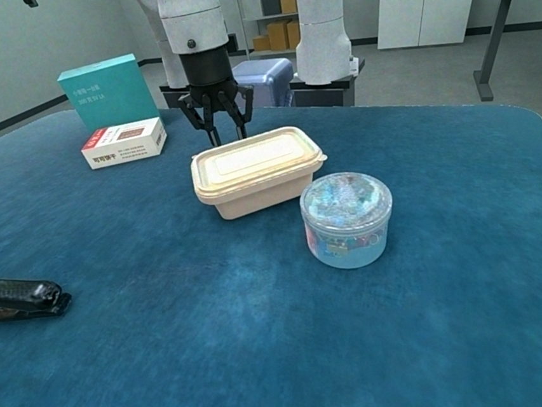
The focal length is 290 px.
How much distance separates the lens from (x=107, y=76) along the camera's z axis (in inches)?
26.15

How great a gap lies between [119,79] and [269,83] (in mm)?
405

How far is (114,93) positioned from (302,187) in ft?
1.76

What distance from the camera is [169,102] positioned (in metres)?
1.04

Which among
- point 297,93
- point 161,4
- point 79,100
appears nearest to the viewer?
point 161,4

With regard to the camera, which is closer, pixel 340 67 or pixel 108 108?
pixel 108 108

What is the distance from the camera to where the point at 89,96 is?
67.1 cm

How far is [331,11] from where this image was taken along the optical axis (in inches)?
26.78

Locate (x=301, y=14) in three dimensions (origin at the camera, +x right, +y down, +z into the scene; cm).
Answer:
(7.6, -46.4, 70.9)

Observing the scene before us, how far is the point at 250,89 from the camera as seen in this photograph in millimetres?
486

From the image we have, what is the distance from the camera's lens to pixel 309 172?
394 millimetres

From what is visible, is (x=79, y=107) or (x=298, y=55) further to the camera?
(x=298, y=55)

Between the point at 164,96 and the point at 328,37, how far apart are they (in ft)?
2.01

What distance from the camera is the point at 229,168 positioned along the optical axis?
1.345 ft

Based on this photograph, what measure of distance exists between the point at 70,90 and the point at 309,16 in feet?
1.87

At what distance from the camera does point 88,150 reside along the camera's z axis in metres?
0.62

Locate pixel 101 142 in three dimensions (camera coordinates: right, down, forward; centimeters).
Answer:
(-36.0, -13.0, 63.2)
